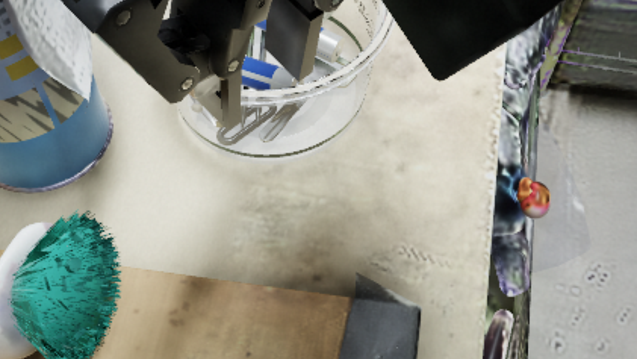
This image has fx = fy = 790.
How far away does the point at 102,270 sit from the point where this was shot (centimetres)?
roughly 29.5 cm
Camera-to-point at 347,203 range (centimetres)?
roughly 36.4 cm
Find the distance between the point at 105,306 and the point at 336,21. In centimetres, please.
roughly 19.2 cm
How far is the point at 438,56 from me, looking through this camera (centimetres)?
roughly 11.1 cm
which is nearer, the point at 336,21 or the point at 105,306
the point at 105,306
